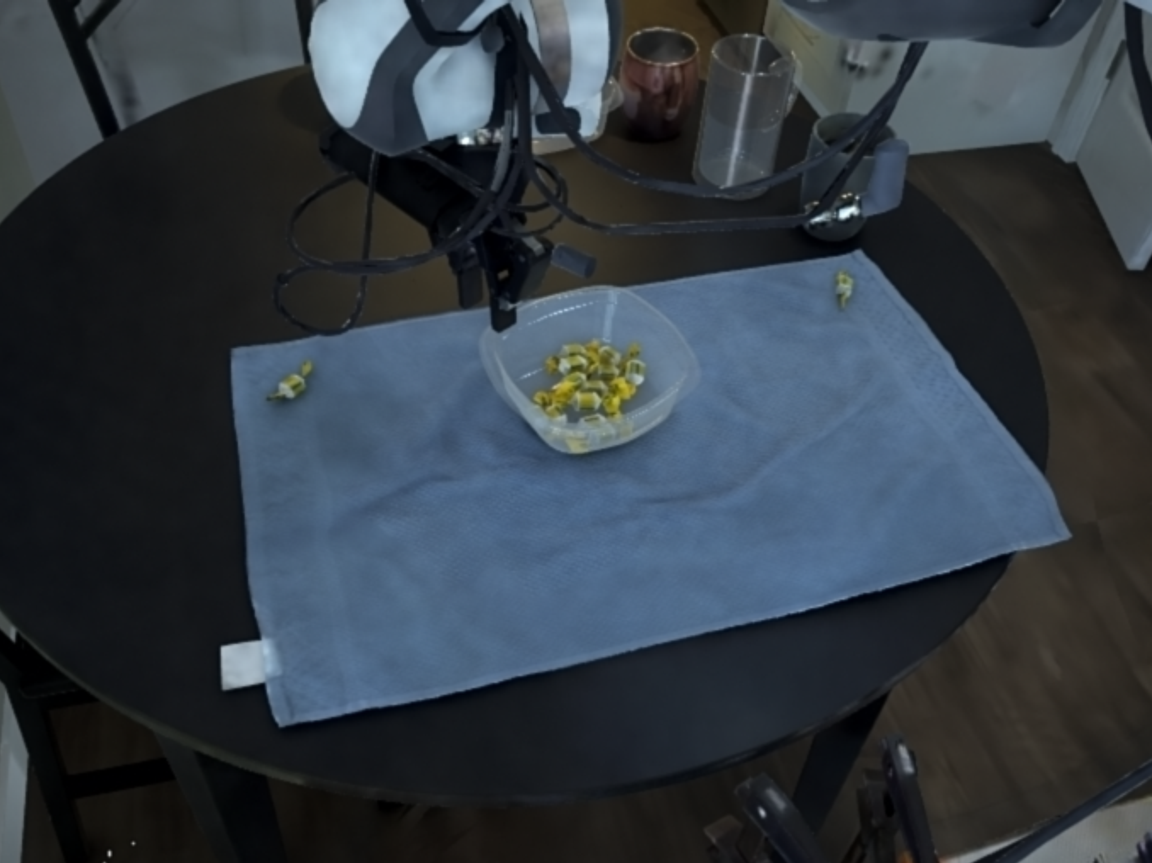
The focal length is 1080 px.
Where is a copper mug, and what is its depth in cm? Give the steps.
Pixel: (672, 75)
Endpoints: (650, 137), (666, 29)
Size in the image = √((666 − 650)² + (137 − 29)²) = 109 px
Real size ≈ 12.7 cm
Distance = focal length × real size / size in the image = 1080 × 12.7 / 109 = 125.8 cm
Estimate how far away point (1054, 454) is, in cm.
205.1
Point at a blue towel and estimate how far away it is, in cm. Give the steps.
Pixel: (739, 503)
Endpoints: (246, 540), (978, 395)
Size in the image = √((978 − 246)² + (540 − 395)²) = 746 px
Real size ≈ 66.5 cm
Distance = focal length × real size / size in the image = 1080 × 66.5 / 746 = 96.3 cm
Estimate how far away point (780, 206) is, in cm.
121.0
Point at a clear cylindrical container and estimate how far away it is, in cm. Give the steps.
Pixel: (743, 78)
Endpoints: (703, 105), (784, 118)
Size in the image = √((784 − 703)² + (118 − 105)²) = 82 px
Real size ≈ 8.7 cm
Distance = focal length × real size / size in the image = 1080 × 8.7 / 82 = 114.6 cm
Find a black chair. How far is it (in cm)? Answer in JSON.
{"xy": [24, 666], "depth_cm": 110.7}
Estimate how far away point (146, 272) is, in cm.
107.2
